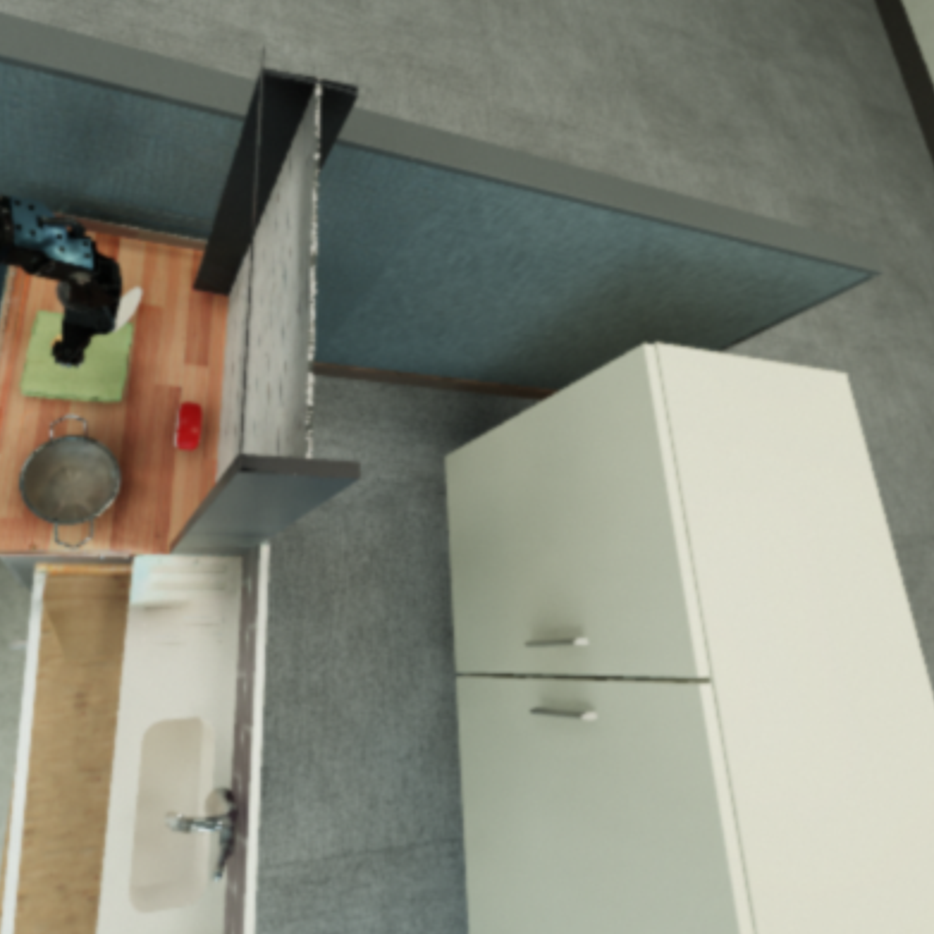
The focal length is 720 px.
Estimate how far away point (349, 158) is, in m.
0.891
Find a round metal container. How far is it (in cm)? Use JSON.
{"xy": [65, 476], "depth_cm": 79.6}
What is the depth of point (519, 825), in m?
1.159
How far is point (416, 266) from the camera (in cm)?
114.6
